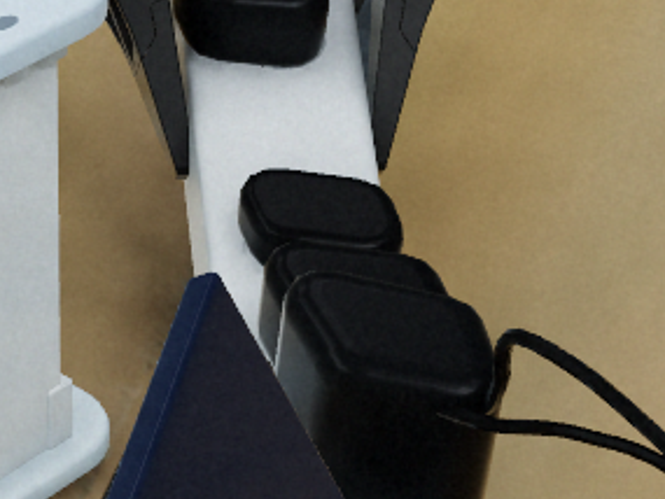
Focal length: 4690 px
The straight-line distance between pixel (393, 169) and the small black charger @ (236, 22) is 0.4 feet.
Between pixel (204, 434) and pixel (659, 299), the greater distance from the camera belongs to pixel (659, 299).
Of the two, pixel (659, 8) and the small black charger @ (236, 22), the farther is pixel (659, 8).
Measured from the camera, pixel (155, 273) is 4.6 feet away.
